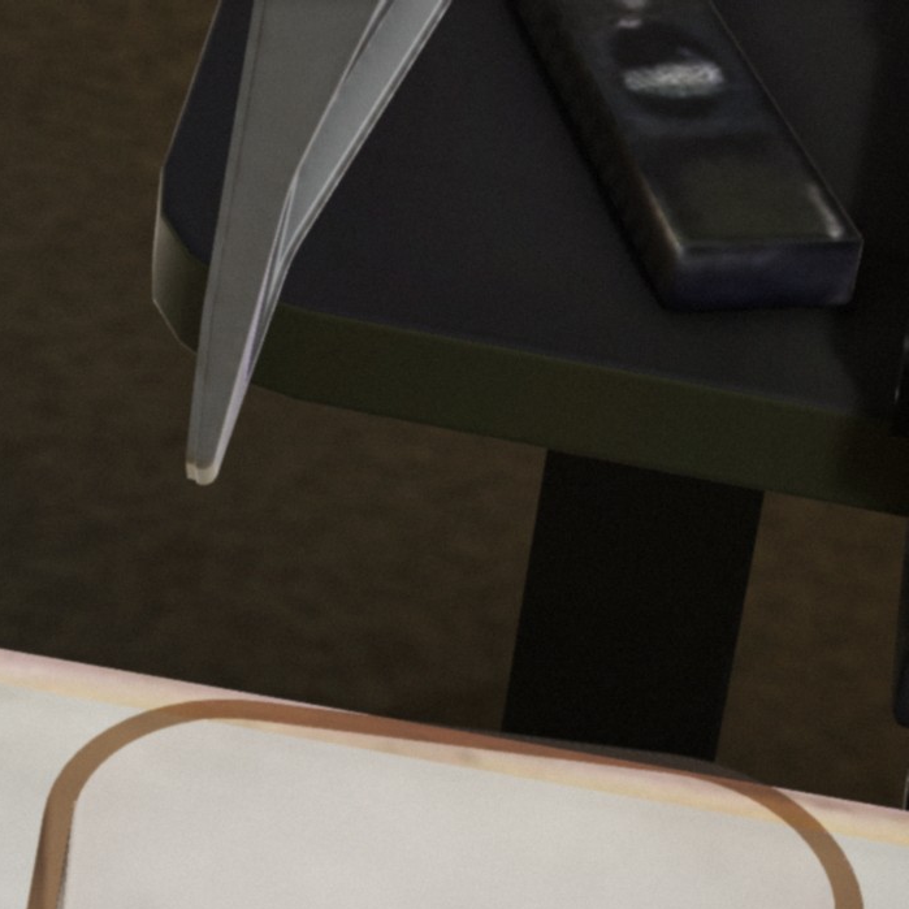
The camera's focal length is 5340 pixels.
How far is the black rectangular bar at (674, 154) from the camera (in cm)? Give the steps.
Real size ≈ 3.8 cm
Endpoints: (607, 188), (777, 104)
Size in pixels = √((777 - 607)² + (188 - 104)²) = 190 px
Depth = focal length × real size / size in pixels = 5340 × 3.8 / 190 = 106.8 cm
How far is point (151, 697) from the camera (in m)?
0.89
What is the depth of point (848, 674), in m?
2.02
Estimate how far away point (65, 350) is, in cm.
212.5
